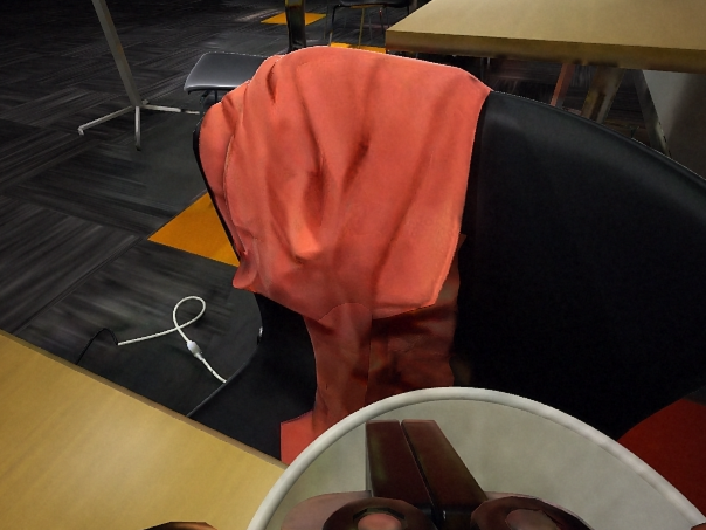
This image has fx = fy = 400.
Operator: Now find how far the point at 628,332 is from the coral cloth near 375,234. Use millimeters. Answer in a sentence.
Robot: From the coral cloth near 375,234 to the point at 628,332 it is 197mm.
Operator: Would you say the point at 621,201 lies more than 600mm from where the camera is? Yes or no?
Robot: no
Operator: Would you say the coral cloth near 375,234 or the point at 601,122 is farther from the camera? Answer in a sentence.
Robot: Between the coral cloth near 375,234 and the point at 601,122, the greater distance from the camera belongs to the point at 601,122.
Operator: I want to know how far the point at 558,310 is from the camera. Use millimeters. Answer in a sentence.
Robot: In this image, the depth of the point at 558,310 is roughly 329mm.
